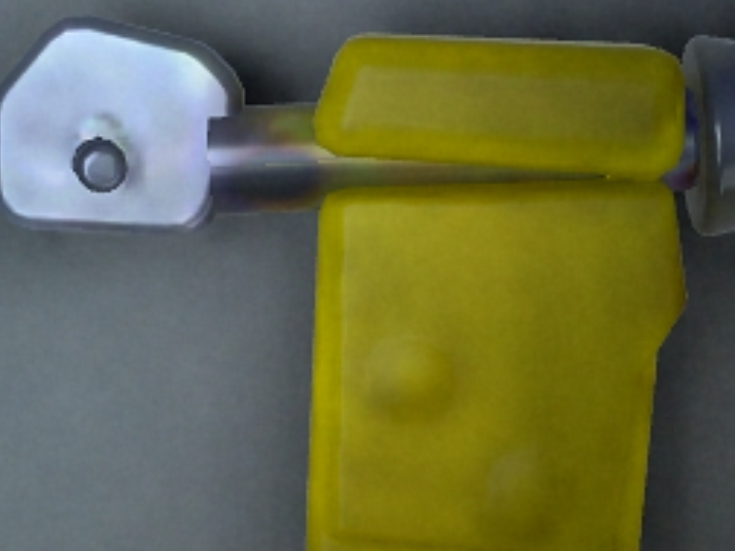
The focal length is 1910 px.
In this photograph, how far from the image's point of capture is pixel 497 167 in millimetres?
102

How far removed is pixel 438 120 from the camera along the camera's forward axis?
0.10 m

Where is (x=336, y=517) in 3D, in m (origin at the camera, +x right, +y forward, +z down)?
(-0.002, 0.104, 0.013)

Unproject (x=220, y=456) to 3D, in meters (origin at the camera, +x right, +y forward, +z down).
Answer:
(-0.009, 0.118, 0.011)

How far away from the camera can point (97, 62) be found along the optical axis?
102mm

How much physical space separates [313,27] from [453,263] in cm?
2.1

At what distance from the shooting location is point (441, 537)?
104 mm

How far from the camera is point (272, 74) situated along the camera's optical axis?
0.12 meters

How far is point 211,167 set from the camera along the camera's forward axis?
0.10m

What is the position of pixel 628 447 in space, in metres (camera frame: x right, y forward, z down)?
(0.014, 0.103, 0.009)

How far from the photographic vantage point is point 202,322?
117mm

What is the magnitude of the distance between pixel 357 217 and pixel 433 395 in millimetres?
10

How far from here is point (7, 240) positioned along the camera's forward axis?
11.6 cm

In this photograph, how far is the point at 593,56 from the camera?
9.9 centimetres
